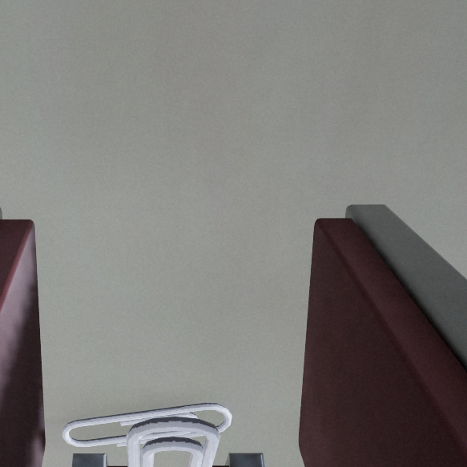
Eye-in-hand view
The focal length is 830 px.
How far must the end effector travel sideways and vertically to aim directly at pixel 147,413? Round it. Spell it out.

Left by zero centimetres, down by four centimetres

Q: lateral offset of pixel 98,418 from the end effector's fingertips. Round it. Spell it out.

Left by one centimetre

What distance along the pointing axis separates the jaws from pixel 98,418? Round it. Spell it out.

Six centimetres

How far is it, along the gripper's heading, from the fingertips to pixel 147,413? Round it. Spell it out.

Five centimetres

